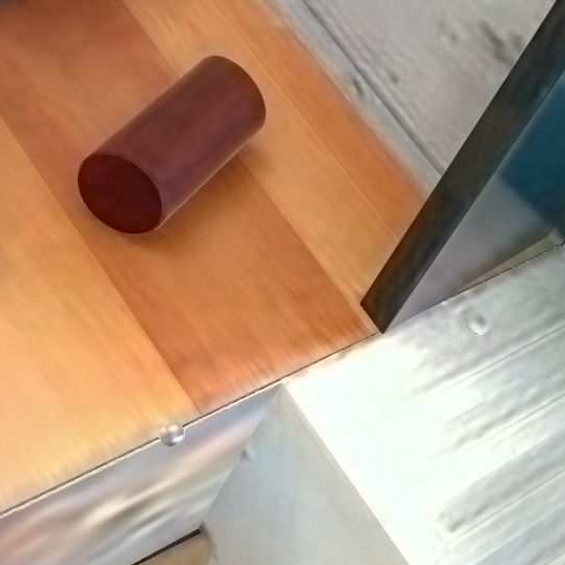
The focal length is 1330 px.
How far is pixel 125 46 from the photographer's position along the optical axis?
1.373 ft

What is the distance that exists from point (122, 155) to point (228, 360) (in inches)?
2.43

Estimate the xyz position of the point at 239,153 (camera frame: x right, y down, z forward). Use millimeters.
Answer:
(-13, -39, 407)

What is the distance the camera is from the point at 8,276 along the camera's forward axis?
0.357 m

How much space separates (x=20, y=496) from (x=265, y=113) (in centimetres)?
13.5

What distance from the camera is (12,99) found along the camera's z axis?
0.392 metres

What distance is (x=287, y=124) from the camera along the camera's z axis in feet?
1.378

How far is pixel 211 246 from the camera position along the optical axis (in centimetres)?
38.3

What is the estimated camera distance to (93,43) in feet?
1.362

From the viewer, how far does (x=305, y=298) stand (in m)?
0.382

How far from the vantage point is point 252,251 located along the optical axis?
1.268 feet

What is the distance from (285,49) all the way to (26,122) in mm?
95

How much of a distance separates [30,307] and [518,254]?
0.154 metres

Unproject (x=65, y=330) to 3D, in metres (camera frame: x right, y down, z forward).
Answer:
(-0.056, 0.012, 0.353)

